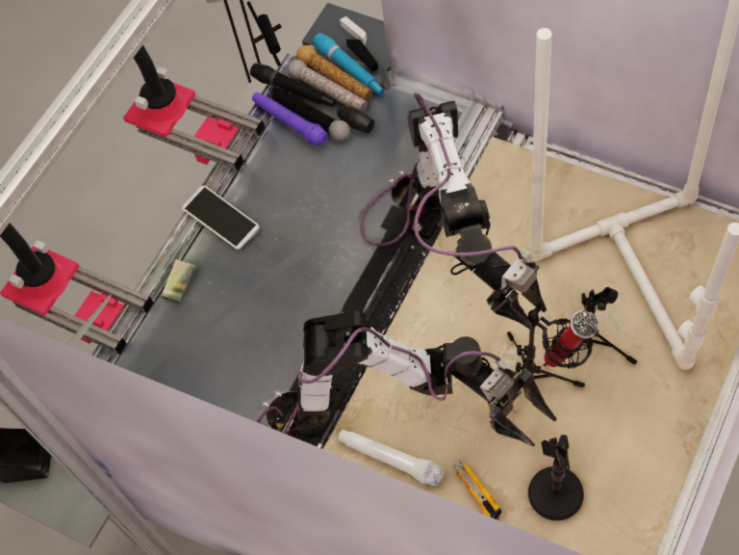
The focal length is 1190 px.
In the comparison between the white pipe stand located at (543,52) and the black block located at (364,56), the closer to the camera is the white pipe stand.
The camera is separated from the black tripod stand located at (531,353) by 2.39 m.
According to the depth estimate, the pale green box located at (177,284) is 2.70 m from the camera.
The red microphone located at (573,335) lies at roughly 2.18 m from the camera.
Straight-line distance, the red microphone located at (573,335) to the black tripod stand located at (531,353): 0.22 m.
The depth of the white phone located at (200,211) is 2.80 m.
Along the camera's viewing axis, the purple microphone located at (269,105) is 2.91 m out.
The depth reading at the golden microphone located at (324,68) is 2.94 m.
